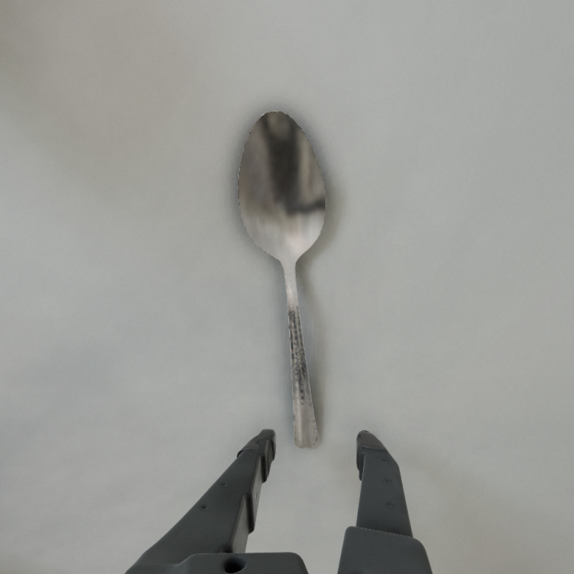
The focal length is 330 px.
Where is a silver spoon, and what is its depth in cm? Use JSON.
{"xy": [283, 192], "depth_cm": 12.6}
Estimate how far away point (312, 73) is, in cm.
11.6
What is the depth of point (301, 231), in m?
0.133
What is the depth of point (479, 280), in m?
0.144
